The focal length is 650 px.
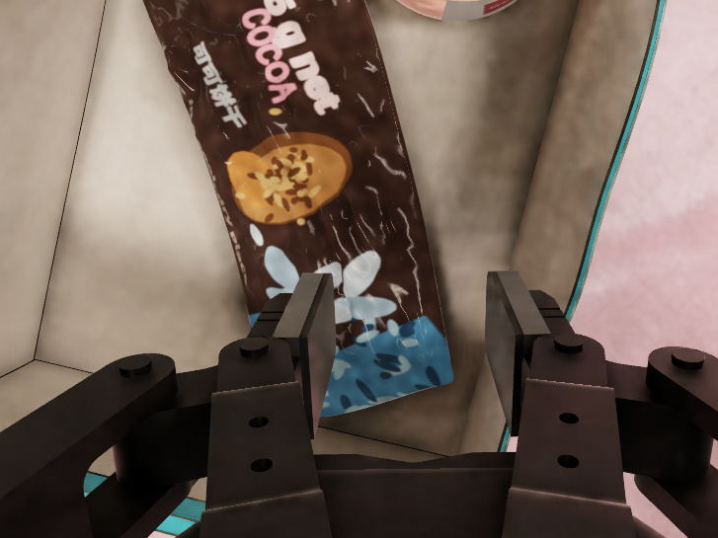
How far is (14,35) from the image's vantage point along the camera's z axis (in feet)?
0.723

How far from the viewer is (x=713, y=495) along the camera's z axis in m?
0.102

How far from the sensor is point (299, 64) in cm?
25.4

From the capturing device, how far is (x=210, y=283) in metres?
0.285

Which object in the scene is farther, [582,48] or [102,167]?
[102,167]

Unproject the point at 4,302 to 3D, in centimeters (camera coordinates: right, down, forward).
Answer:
(-13.4, 1.3, 26.0)

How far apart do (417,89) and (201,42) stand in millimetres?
89

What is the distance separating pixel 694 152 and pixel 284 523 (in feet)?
0.895

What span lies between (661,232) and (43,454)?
0.261 metres

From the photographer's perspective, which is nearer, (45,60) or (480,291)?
(45,60)

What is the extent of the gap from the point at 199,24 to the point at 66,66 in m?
0.052

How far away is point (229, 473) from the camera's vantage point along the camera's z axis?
0.248ft

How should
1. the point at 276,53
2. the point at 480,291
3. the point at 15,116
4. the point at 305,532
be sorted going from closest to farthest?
the point at 305,532, the point at 15,116, the point at 276,53, the point at 480,291

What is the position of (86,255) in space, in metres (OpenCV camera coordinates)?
(-0.115, -0.006, 0.286)

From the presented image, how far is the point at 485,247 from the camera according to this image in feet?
0.912

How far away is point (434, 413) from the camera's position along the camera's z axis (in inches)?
11.27

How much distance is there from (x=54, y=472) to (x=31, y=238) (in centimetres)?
20.1

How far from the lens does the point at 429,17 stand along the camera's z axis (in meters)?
0.269

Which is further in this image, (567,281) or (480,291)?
(480,291)

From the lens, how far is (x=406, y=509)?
7.7 cm

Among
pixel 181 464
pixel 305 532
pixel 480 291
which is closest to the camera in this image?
pixel 305 532

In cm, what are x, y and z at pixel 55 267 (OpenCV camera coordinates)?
(-12.8, -0.1, 28.7)

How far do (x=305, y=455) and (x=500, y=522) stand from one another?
0.078ft
